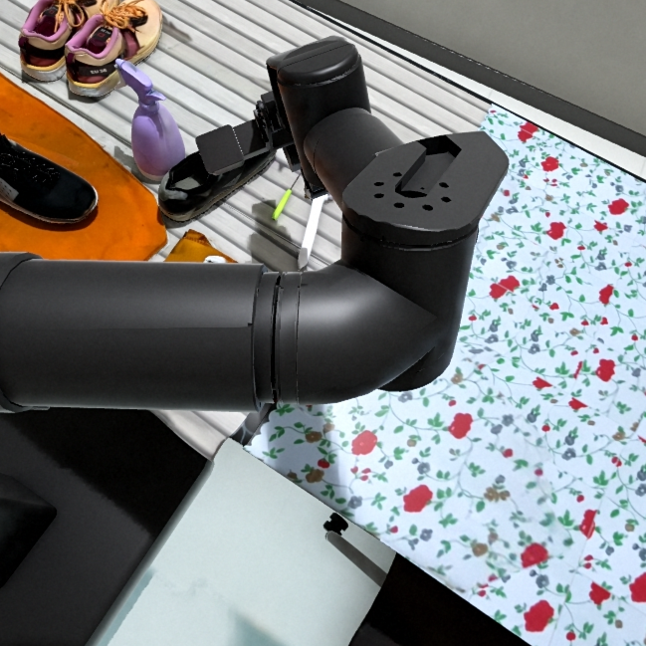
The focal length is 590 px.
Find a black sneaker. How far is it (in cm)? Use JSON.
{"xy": [45, 184], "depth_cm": 90.2}
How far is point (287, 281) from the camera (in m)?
0.32
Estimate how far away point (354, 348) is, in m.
0.30
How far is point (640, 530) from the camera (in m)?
0.84
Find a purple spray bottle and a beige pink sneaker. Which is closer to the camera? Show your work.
Purple spray bottle: at (166, 143), depth ≈ 92.7 cm
Beige pink sneaker: at (121, 29), depth ≈ 103.0 cm
Comparison: 92.7 < 103.0
Answer: purple spray bottle
